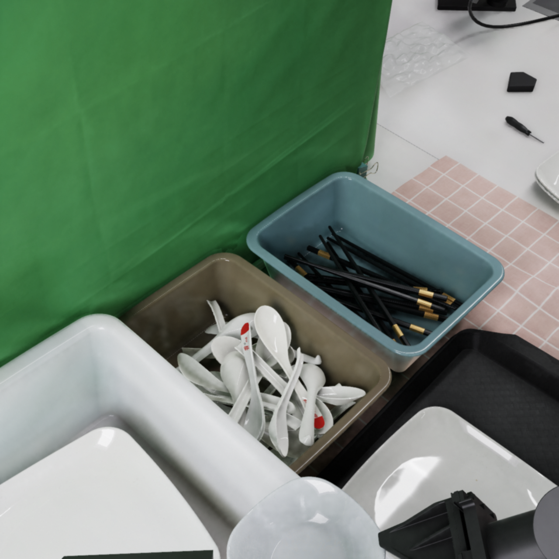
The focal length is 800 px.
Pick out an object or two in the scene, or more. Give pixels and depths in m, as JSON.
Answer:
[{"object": "black chopstick", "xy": [387, 315], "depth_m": 1.119}, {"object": "white spoon", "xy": [253, 418], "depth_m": 0.953}]

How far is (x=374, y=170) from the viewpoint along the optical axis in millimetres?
1375

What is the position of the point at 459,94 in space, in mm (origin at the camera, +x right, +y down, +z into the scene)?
(344, -353, 1541)

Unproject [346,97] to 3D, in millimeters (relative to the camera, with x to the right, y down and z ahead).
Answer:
(95, -256, 1131)

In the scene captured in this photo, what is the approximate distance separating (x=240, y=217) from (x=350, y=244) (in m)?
0.212

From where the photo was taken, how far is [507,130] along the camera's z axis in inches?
57.84

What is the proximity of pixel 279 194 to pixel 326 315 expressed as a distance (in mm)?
185

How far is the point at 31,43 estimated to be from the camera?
2.206 ft

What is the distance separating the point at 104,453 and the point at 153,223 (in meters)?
0.272

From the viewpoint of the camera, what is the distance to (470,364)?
109.4cm

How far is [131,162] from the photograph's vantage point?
2.820 feet

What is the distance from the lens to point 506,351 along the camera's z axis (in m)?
1.087

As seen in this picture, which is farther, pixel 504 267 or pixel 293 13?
pixel 504 267

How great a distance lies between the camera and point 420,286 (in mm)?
1170

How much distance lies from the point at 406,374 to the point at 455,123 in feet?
1.943

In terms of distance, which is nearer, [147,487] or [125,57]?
[125,57]

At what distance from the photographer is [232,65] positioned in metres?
0.894

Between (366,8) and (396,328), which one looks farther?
(396,328)
